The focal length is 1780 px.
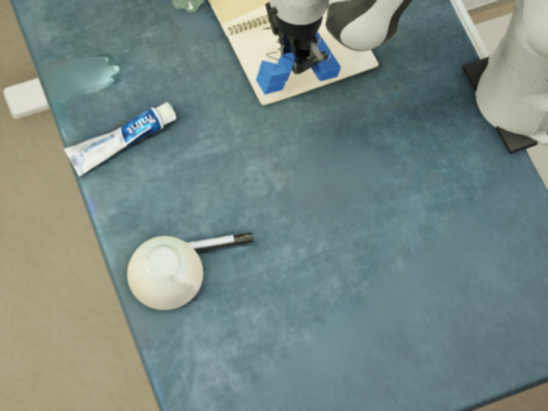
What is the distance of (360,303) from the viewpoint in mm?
2675

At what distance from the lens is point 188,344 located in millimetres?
2624

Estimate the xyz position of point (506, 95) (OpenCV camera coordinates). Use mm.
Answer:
(361, -171, 2770)

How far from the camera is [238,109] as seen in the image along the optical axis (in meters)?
2.816

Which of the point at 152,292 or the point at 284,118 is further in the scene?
the point at 284,118

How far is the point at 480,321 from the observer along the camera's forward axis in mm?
2675

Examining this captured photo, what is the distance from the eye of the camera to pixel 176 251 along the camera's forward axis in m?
2.620

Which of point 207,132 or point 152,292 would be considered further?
point 207,132

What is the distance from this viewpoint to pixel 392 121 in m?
2.826

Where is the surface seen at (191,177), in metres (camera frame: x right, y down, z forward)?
(-0.127, -0.043, 2.753)

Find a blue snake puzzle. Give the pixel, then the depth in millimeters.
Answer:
[276,75], 2756 millimeters

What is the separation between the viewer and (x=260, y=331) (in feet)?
8.668

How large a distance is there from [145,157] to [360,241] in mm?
358

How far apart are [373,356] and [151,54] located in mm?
617

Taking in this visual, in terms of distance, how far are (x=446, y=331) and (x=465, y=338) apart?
0.097 feet

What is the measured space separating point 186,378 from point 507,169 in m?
0.616

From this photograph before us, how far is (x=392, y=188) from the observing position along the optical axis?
9.085 feet
